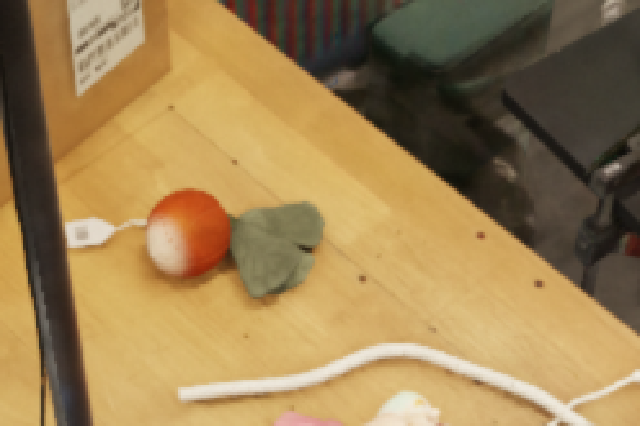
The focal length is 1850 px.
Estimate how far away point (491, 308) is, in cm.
180.3
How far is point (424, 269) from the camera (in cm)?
183.3
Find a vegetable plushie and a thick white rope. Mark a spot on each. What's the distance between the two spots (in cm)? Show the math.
Vegetable plushie: pixel (176, 228), depth ≈ 178.0 cm
Thick white rope: pixel (212, 391), depth ≈ 172.1 cm
Offset in the image plane ≈ 15.4 cm
Depth offset = 178.0 - 172.1 = 5.9 cm
Distance = √(offset in the image plane² + depth offset²) = √(15.4² + 5.9²) = 16.5 cm
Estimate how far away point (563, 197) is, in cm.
302.2
